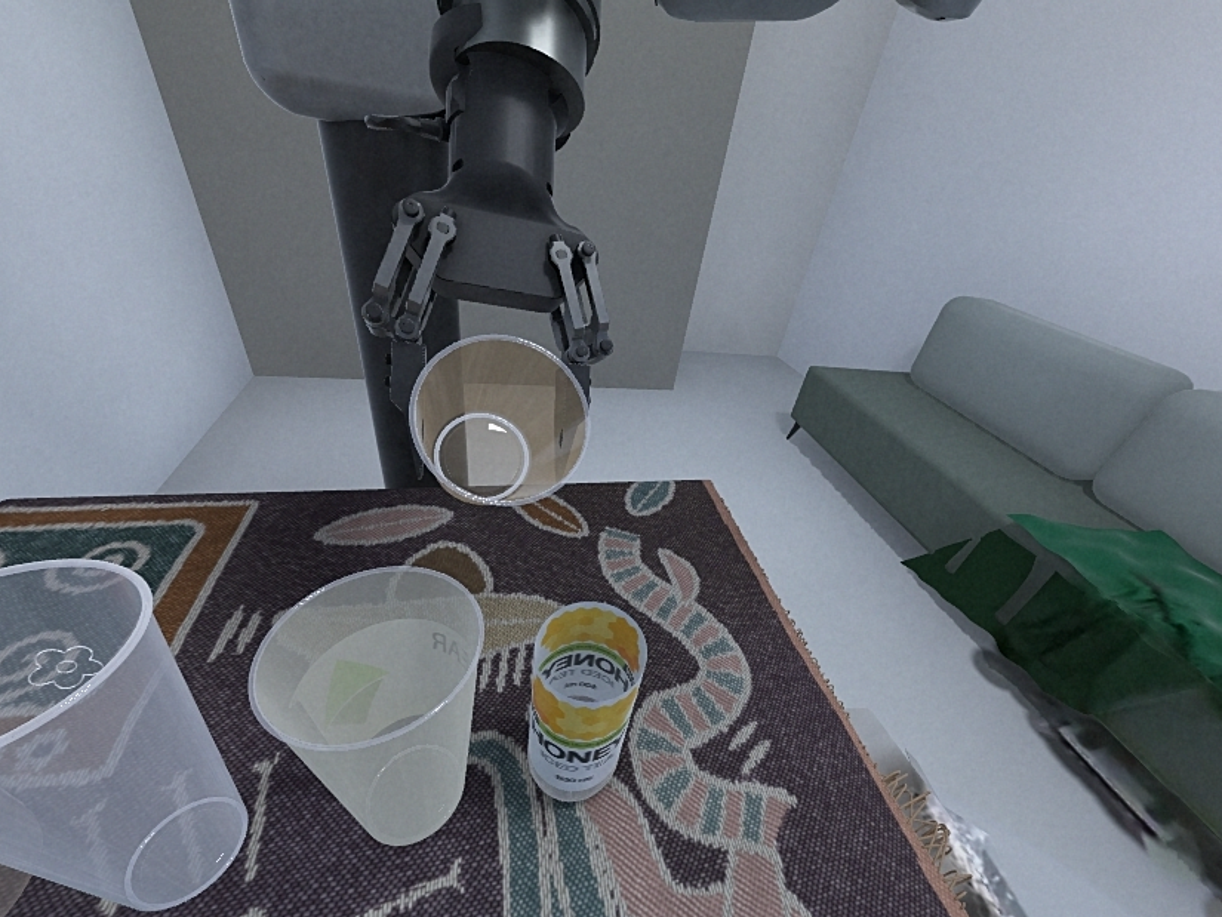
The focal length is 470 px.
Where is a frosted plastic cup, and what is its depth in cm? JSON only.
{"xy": [45, 699], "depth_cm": 19.5}
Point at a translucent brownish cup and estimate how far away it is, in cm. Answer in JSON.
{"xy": [479, 419], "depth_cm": 27.8}
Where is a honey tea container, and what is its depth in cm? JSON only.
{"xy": [582, 754], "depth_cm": 25.2}
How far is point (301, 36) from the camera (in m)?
0.41
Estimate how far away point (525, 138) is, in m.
0.21
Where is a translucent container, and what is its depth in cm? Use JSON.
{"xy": [341, 701], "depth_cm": 24.5}
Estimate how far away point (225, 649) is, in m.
0.33
